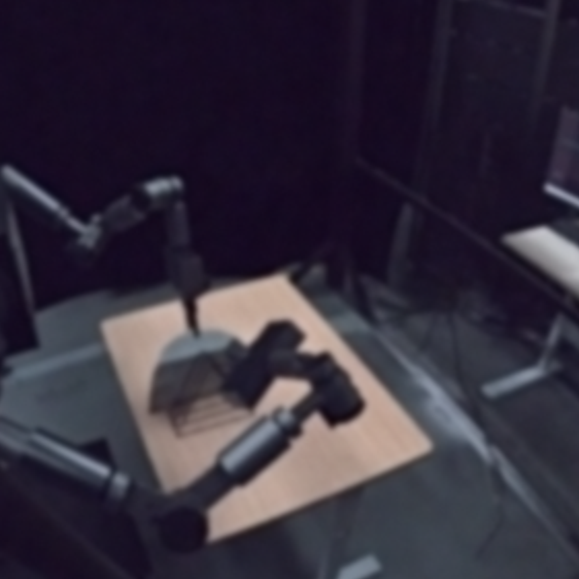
Prompt: What's the depth of the point at (155, 254) in this frame (feet)? Number only.
Response: 9.5

Prompt: Measure the point at (155, 254) to the point at (46, 134), straight line. (Unit: feet) Number only.
Response: 2.9

Prompt: Depth check: is the point at (305, 202) in front of the point at (499, 163) from the camera's point of view? (yes/no)
Response: No

